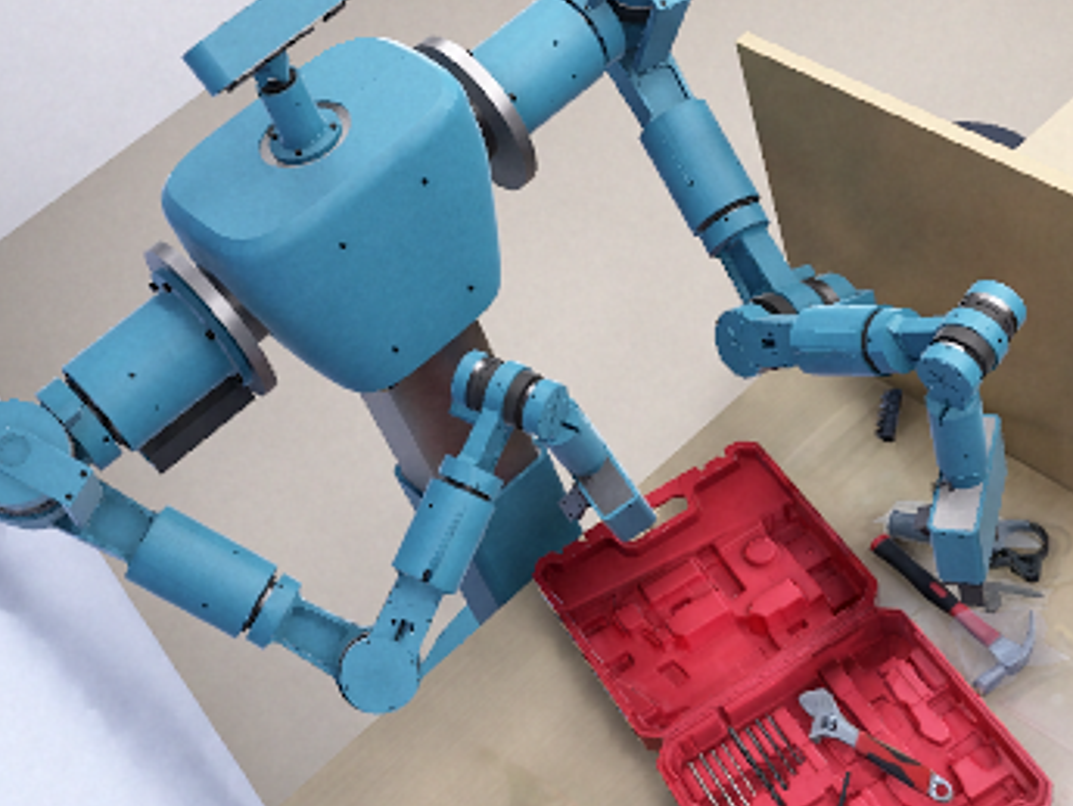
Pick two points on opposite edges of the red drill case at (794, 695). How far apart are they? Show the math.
Real span ≈ 30.5 cm
Endpoints: (662, 780), (910, 622)
Span in pixels = sqrt((910 - 662)^2 + (780 - 622)^2) = 294 px
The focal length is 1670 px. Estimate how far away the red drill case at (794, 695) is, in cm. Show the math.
Distance = focal length * real span / span in pixels = 1670 * 30.5 / 294 = 173.2 cm
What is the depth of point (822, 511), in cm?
188.3
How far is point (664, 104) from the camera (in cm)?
177.9
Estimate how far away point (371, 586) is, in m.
2.972
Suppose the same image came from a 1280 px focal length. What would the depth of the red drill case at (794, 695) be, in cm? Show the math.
Distance = focal length * real span / span in pixels = 1280 * 30.5 / 294 = 132.8 cm
